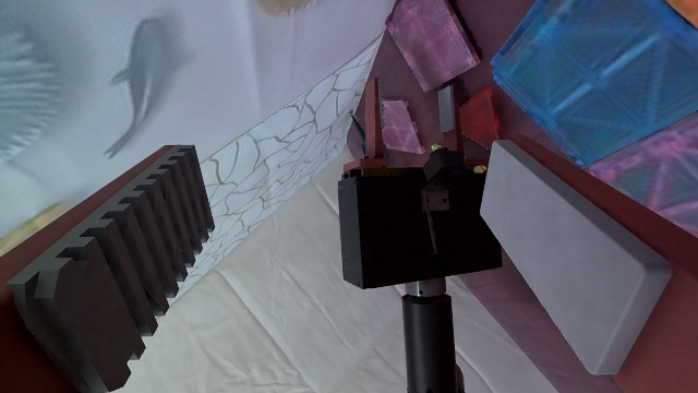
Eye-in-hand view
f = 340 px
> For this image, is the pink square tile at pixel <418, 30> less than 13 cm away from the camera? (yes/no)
no
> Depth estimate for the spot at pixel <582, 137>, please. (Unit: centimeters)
18.1
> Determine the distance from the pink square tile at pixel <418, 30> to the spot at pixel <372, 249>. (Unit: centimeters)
20.3
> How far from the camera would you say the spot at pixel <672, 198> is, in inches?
6.5
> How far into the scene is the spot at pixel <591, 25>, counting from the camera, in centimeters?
14.8
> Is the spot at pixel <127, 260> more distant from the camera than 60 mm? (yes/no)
no
